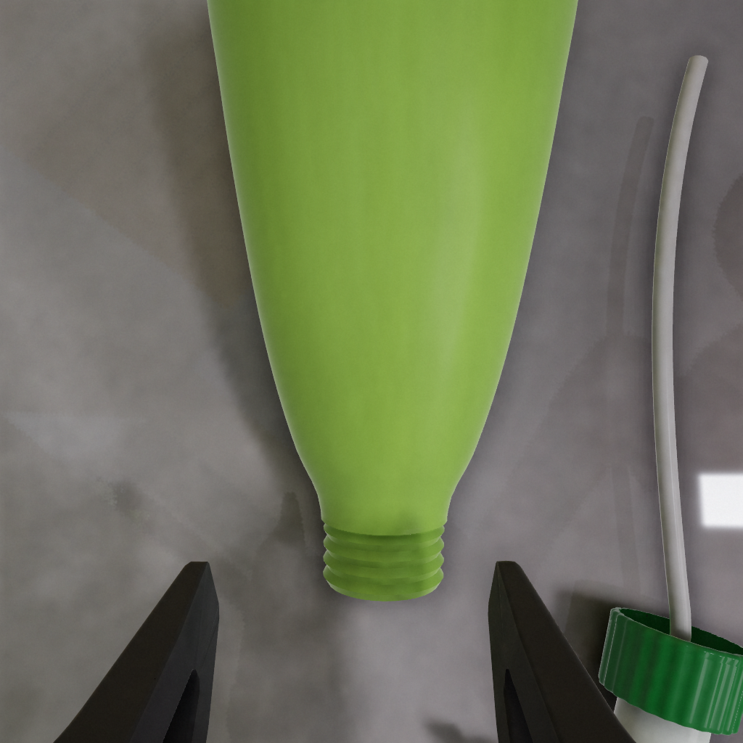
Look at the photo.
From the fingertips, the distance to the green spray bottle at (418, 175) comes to 2.6 inches.
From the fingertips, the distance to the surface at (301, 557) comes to 2.2 inches.
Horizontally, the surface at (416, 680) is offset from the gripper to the right.
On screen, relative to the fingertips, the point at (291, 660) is lower.
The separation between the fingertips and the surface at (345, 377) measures 1.3 inches.
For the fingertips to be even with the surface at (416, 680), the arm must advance 0.6 inches.
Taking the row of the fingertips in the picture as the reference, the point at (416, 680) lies below it.
